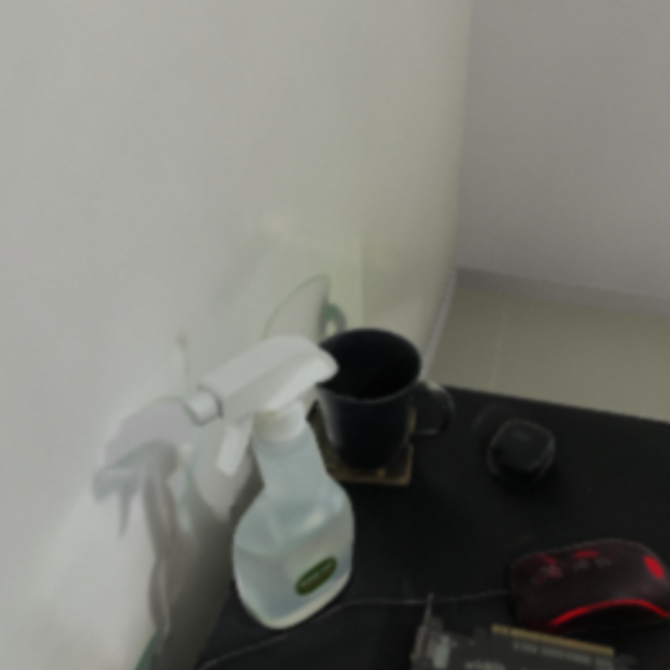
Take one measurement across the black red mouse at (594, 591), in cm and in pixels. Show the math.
Real size ≈ 6.4 cm
Opposite edges: (588, 542), (599, 628)
Apparent size = √((599 - 588)² + (628 - 542)²) = 87 px
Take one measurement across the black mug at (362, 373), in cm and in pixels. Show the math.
Real size ≈ 11.4 cm
Opposite edges: (339, 332), (402, 444)
Apparent size = √((402 - 339)² + (444 - 332)²) = 129 px
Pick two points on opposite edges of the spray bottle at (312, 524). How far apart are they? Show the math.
Real size ≈ 8.2 cm
Opposite edges: (238, 524), (354, 524)
Apparent size = 354 - 238 = 116 px
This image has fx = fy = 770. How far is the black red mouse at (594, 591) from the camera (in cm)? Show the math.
Distance = focal length · real size / apparent size = 770 · 6.4 / 87 = 56.6 cm
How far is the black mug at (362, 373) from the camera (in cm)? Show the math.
Distance = focal length · real size / apparent size = 770 · 11.4 / 129 = 68.0 cm
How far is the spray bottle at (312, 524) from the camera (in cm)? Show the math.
Distance = focal length · real size / apparent size = 770 · 8.2 / 116 = 54.4 cm
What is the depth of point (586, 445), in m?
0.723
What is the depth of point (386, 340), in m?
0.676
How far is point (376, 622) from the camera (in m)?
0.578
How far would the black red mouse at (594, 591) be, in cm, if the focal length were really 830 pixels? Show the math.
Distance = focal length · real size / apparent size = 830 · 6.4 / 87 = 61.1 cm
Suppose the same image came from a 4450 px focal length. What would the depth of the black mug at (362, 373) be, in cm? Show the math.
Distance = focal length · real size / apparent size = 4450 · 11.4 / 129 = 393.3 cm
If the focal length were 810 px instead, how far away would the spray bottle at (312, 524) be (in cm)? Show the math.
Distance = focal length · real size / apparent size = 810 · 8.2 / 116 = 57.3 cm
